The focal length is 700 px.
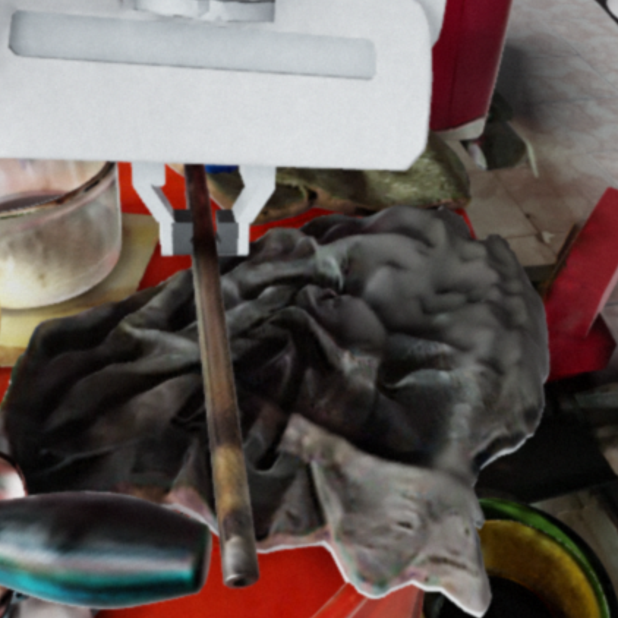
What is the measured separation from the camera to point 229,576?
229 millimetres

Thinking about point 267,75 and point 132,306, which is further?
point 132,306

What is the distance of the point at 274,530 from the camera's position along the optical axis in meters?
0.26

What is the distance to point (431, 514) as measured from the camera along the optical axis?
25.1cm

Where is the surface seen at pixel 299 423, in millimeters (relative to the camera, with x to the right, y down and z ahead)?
(-4, 50, 296)

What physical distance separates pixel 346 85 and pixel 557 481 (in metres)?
1.16

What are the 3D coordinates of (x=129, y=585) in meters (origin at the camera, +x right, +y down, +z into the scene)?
(-0.045, 0.070, 0.173)

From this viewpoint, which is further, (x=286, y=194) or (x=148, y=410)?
(x=286, y=194)

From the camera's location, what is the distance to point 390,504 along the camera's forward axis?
25.7cm

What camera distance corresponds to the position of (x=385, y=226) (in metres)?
0.38

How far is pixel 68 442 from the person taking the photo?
0.30 m

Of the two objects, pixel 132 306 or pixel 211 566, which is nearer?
pixel 211 566

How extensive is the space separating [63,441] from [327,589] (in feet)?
0.42

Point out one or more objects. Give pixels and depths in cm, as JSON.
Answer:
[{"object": "metal tube", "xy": [204, 281], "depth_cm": 32.6}, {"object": "red rectangular block", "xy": [592, 264], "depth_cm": 143.1}, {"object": "handle", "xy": [90, 552], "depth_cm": 17.2}]

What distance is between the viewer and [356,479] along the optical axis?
0.28 metres

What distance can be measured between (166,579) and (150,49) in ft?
0.67

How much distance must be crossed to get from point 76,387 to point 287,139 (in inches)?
5.61

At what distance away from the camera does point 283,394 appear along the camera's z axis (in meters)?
0.32
